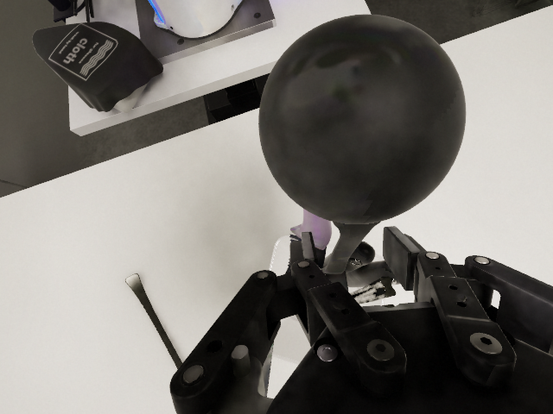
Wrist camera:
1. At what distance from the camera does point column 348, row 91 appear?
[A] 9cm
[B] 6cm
[A] 9cm
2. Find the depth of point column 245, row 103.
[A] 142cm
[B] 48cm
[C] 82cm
[C] 82cm
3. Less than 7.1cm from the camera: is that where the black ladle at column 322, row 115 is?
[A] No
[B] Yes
[A] No
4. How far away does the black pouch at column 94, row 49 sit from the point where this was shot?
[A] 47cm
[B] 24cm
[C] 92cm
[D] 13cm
[A] 47cm
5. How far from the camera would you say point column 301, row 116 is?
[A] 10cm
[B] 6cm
[A] 10cm
